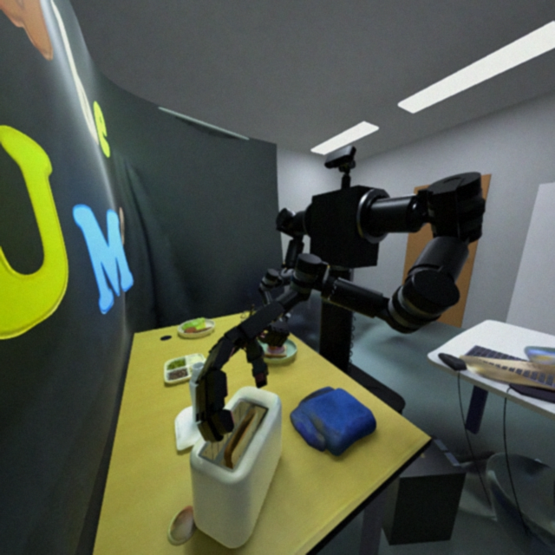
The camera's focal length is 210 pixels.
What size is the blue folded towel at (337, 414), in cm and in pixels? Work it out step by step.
Physical span ≈ 21.0 cm
Endpoints: (303, 439), (358, 400)
Apparent span = √((358 − 303)² + (439 − 400)²) = 67 px
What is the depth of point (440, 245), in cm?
57.8
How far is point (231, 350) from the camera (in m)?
0.373
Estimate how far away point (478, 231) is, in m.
0.623
